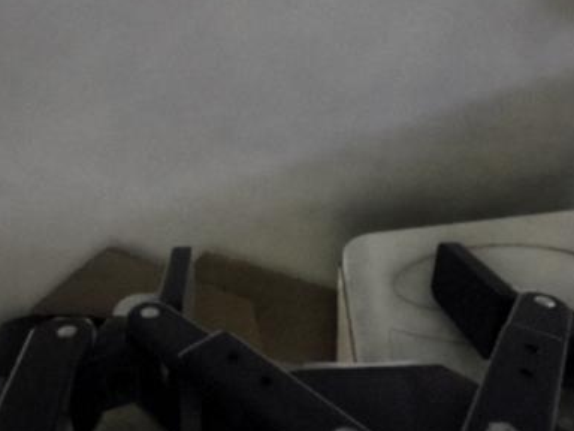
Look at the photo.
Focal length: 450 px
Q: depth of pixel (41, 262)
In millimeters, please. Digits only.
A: 234
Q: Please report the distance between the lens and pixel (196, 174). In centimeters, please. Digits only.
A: 18.5
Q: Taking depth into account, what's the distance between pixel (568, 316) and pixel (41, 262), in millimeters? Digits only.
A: 234
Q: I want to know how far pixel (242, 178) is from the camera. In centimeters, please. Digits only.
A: 18.9
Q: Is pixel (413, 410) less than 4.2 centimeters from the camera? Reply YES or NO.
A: NO
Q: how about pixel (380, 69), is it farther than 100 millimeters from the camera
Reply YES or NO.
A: YES
